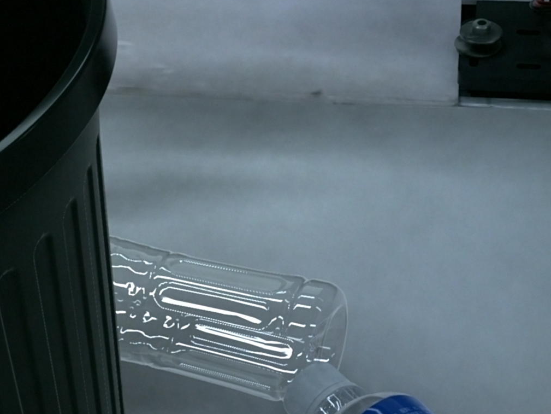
<question>Depth estimate for the surface at (142, 66), please.
A) 1398 mm B) 826 mm</question>
<answer>B</answer>
<question>How far apart are the surface at (308, 52) and the surface at (487, 221) in real space, point to point?
A) 207 mm B) 333 mm</question>
<answer>A</answer>
<question>What's the distance from my viewpoint to the surface at (487, 221)?
A) 368 mm B) 686 mm C) 197 mm D) 1281 mm</question>
<answer>B</answer>
<question>Does the surface at (84, 383) appear closer to the camera than the surface at (190, 155) in this picture?
A) Yes B) No</question>
<answer>A</answer>
<question>What's the camera's distance to the surface at (308, 52)?
A) 828 mm B) 572 mm</question>
<answer>A</answer>
<question>Please report the distance between the lens and the surface at (525, 47).
A) 1223 mm B) 2887 mm C) 796 mm D) 1879 mm</question>
<answer>C</answer>
